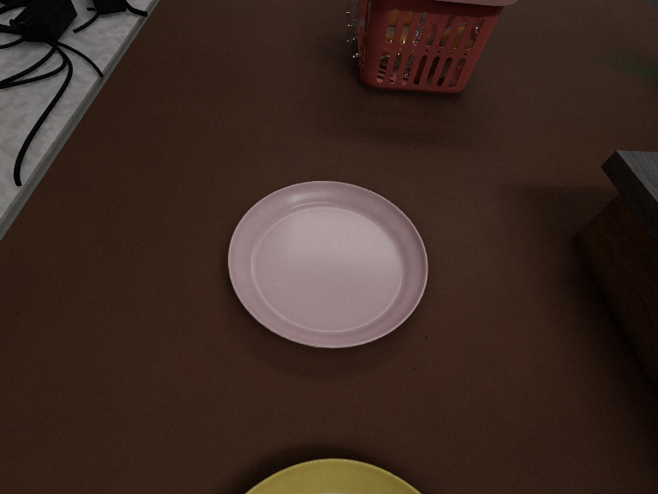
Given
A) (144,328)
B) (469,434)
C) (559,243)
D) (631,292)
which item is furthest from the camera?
(559,243)

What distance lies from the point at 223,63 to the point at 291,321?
1.538ft

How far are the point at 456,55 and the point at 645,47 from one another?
562 mm

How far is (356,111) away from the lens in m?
0.510

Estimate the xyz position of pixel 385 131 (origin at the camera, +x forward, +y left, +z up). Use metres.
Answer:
(0.485, -0.079, 0.163)

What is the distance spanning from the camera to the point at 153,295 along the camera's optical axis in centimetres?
31.4

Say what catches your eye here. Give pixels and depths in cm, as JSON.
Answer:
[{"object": "pale pink plate", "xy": [308, 240], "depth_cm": 35.8}, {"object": "small pink basket", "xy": [470, 12], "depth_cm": 44.0}]

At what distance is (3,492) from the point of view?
225mm

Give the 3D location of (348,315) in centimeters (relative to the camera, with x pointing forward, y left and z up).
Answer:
(31.2, -1.8, -6.2)

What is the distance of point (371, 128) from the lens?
487 mm

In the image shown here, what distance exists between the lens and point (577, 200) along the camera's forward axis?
1.416 ft

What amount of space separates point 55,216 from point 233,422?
0.939ft

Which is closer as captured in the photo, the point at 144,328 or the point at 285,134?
the point at 144,328

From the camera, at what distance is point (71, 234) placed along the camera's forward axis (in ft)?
1.134

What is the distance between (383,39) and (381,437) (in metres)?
0.483

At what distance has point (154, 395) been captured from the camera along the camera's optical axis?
0.265 m

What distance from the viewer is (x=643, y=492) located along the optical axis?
252 mm

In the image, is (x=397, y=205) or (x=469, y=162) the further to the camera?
(x=469, y=162)
